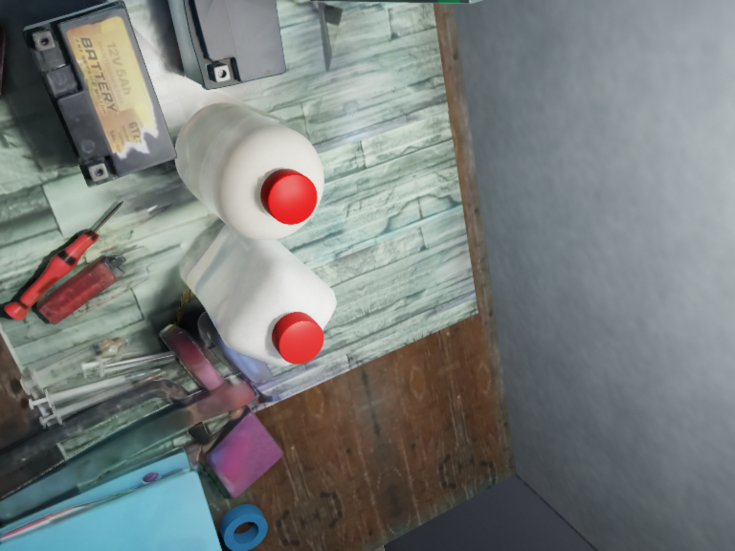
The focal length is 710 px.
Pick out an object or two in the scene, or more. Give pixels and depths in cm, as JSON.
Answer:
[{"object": "dark grey battery", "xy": [117, 133], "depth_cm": 50.0}, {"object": "clear syringes", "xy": [55, 397], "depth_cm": 62.5}]

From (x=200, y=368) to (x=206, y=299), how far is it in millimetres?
114

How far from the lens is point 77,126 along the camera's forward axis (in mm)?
488

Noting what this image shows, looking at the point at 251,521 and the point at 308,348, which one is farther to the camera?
the point at 251,521

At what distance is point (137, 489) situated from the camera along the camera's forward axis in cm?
68.6

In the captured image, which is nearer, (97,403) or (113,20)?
(113,20)

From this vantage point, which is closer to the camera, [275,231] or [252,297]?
[275,231]

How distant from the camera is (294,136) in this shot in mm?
482

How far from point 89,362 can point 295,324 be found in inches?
9.53

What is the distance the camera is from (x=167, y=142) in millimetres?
516

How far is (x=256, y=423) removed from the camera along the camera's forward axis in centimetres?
71.4

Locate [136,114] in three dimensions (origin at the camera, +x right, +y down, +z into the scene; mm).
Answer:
(-164, -114, 501)

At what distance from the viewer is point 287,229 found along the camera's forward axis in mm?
486

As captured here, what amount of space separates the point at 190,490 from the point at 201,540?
5.0cm

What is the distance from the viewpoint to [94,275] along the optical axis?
60.1 cm

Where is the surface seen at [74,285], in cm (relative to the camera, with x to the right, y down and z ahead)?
(-24.8, 0.9, 59.7)

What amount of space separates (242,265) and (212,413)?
0.682 feet

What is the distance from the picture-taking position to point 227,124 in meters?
0.522
